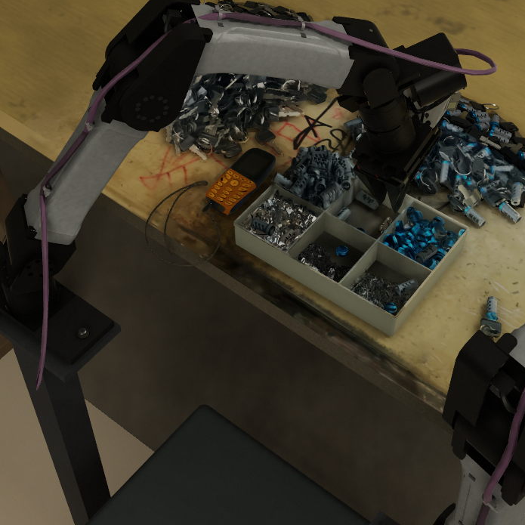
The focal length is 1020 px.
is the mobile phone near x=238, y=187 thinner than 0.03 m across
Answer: No
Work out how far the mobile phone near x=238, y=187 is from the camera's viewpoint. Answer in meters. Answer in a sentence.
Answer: The mobile phone near x=238, y=187 sits about 1.40 m away.
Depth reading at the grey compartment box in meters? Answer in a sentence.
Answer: That's 1.35 m.
